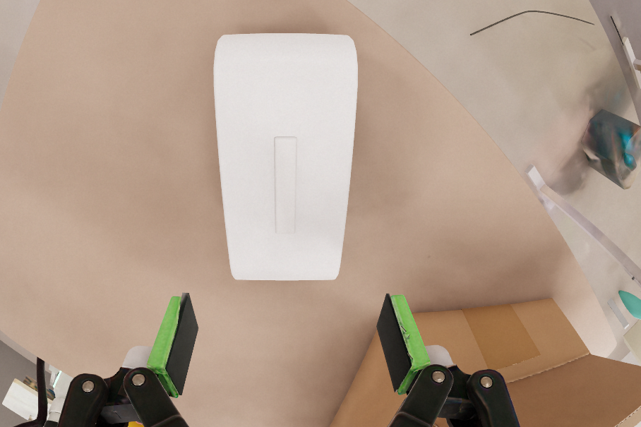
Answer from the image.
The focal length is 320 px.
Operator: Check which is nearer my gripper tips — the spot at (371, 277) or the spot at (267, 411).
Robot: The spot at (371, 277).
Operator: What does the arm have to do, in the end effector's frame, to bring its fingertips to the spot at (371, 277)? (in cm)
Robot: 7.4 cm to the right, 8.0 cm down, 9.6 cm forward.
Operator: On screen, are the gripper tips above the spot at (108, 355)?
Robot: Yes.
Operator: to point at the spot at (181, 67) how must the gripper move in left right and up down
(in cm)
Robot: 6.6 cm to the left, 9.2 cm up.
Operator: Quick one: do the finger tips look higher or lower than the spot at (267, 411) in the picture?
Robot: Higher.
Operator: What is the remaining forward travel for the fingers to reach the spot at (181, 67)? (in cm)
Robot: 9.6 cm.
